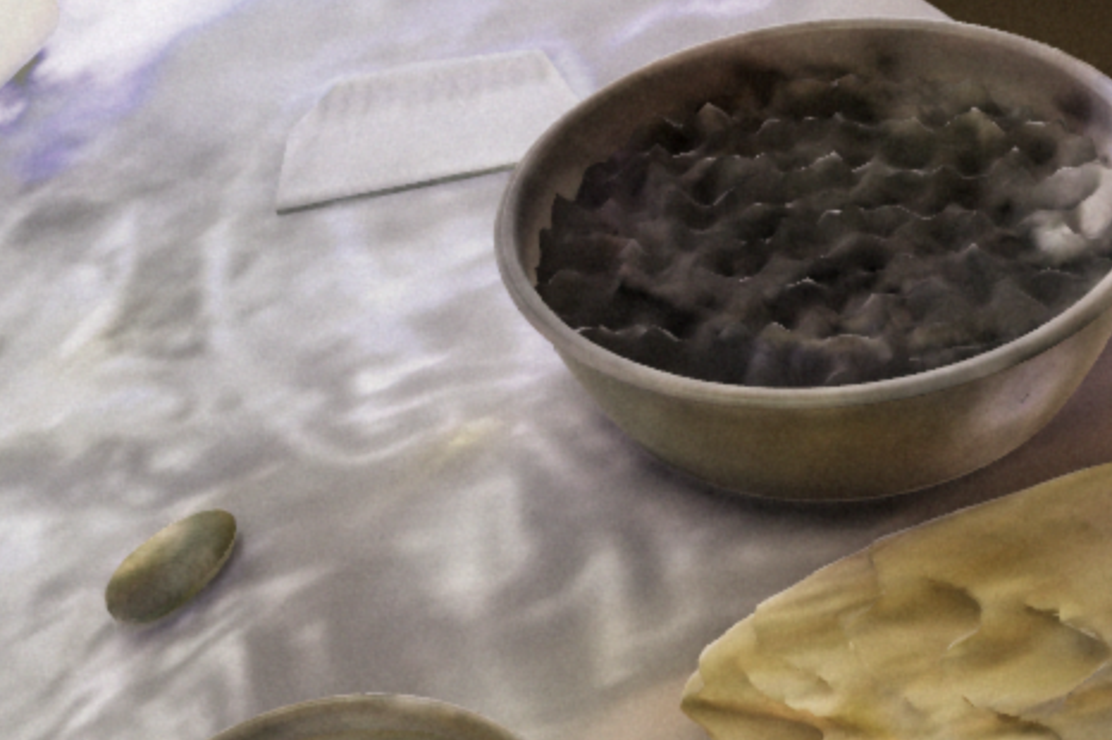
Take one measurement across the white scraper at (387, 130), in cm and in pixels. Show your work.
Real span ≈ 14.9 cm
Edges: (286, 151), (574, 93)
Apparent span = √((574 − 286)² + (151 − 93)²) = 294 px
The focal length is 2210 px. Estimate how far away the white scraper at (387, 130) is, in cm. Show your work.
Distance = focal length × real span / apparent span = 2210 × 14.9 / 294 = 112.0 cm
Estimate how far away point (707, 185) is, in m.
0.944
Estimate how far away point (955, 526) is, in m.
0.788
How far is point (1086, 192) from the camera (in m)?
0.892
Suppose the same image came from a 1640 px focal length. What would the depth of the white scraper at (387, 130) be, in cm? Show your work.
Distance = focal length × real span / apparent span = 1640 × 14.9 / 294 = 83.1 cm
